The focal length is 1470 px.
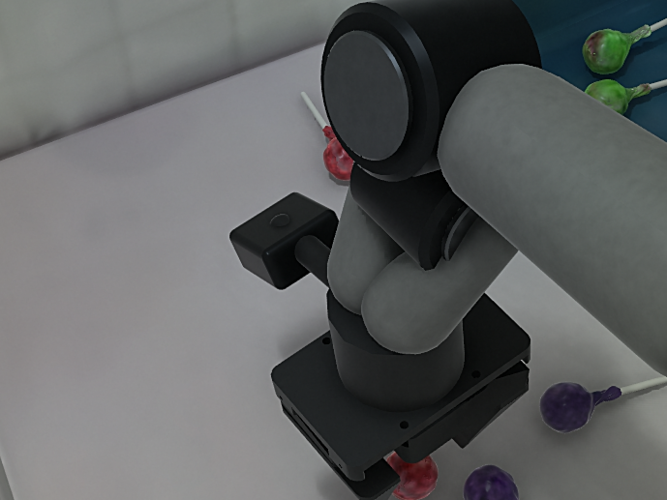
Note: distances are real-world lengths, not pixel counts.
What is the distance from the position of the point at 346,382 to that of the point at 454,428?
0.055 metres

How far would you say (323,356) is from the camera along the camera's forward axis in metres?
0.658

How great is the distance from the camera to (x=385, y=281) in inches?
23.23

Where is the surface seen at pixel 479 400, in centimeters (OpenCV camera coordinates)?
(6.5, 6.8, 65.7)

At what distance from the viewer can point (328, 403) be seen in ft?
2.107

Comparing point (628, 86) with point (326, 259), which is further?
point (628, 86)

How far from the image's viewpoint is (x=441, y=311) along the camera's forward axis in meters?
0.580

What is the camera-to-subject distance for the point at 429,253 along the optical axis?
562mm

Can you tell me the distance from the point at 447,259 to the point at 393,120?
0.079m

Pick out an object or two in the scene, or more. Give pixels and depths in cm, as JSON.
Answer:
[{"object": "green lollipop", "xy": [602, 91], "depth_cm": 86.4}, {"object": "purple lollipop", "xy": [500, 490], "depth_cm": 71.6}]

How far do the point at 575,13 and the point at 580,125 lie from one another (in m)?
0.471

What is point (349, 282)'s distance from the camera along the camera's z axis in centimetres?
60.2

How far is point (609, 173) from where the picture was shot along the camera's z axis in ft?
1.496

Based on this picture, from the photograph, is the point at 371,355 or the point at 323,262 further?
the point at 323,262

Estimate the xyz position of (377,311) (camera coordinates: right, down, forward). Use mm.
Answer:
(18, 25, 591)

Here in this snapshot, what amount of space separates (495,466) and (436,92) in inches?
11.16

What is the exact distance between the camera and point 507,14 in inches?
20.60

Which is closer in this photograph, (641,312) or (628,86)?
(641,312)
